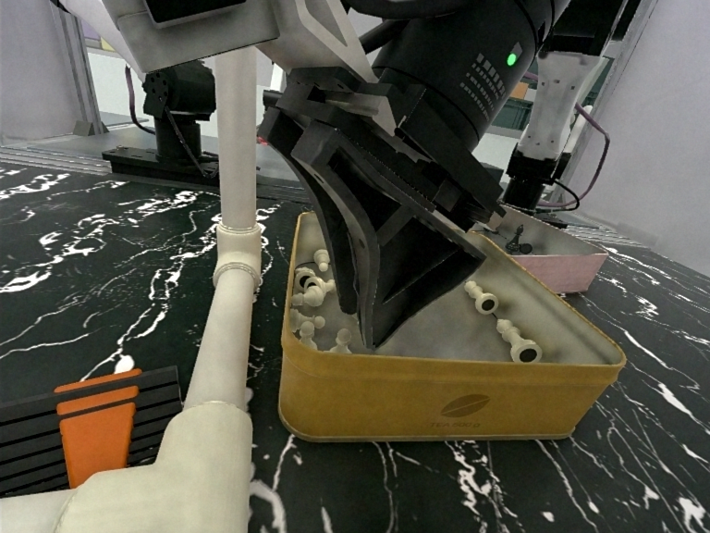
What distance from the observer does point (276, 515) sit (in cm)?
12.5

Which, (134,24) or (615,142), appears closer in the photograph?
(134,24)

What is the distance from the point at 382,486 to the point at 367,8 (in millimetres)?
189

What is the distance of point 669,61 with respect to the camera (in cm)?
64.1

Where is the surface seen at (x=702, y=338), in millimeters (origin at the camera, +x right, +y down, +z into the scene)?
(357, 74, 317)

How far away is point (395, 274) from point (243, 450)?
98 millimetres

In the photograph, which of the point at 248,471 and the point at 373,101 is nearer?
the point at 373,101

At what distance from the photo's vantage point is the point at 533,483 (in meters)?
0.154

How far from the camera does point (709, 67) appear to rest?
57.8 cm

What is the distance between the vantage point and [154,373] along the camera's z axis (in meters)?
0.155

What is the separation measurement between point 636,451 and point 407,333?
148 mm

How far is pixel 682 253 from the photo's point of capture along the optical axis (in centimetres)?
57.4

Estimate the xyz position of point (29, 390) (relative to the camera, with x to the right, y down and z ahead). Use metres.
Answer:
(-0.161, 0.061, 0.153)

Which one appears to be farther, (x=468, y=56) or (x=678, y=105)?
(x=678, y=105)

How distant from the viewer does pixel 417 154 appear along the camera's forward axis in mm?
129

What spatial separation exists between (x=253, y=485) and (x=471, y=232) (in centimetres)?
27.0

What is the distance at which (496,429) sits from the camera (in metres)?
0.168
